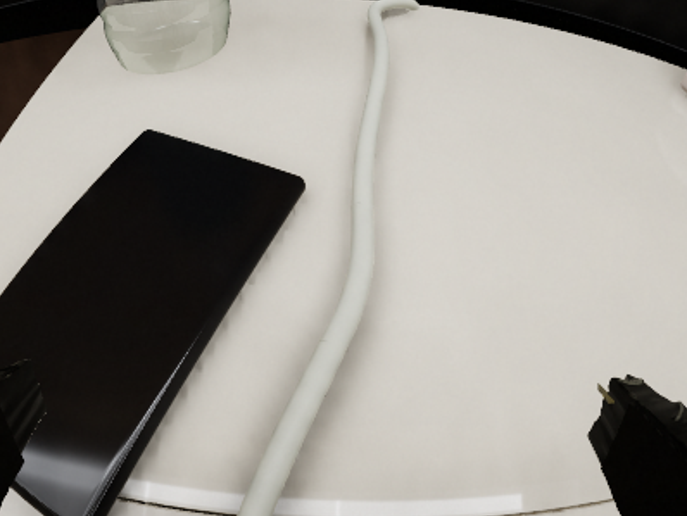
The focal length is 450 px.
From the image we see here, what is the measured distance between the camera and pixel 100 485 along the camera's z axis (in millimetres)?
94

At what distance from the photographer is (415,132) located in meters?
0.190

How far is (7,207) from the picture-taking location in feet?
0.499

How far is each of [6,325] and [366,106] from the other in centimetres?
15.9

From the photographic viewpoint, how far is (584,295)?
0.149 meters

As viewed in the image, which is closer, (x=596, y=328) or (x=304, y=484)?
(x=304, y=484)

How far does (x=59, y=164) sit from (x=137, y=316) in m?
0.096

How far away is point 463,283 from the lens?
0.148 m

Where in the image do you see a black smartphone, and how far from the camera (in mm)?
[128, 342], 118 mm

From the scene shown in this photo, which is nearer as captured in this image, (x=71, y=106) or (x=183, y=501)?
(x=183, y=501)

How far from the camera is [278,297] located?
140 mm

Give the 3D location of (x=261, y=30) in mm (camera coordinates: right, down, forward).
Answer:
(-46, -132, 237)

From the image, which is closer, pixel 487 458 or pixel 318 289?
pixel 487 458

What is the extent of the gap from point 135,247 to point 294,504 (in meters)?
0.093

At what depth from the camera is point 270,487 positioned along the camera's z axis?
0.092 m

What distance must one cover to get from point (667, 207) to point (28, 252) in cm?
27.8

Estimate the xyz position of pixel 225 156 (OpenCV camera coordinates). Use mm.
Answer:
(-44, -38, 163)

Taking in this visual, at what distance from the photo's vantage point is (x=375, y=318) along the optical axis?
0.138 meters
